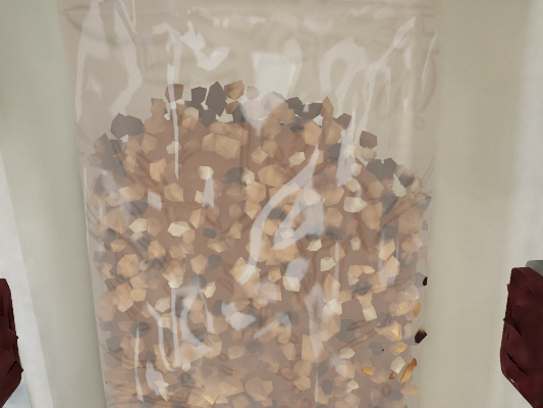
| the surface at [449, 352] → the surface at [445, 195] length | 4.3 centimeters |
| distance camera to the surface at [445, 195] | 13.1 centimeters |
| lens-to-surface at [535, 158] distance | 10.6 centimeters |
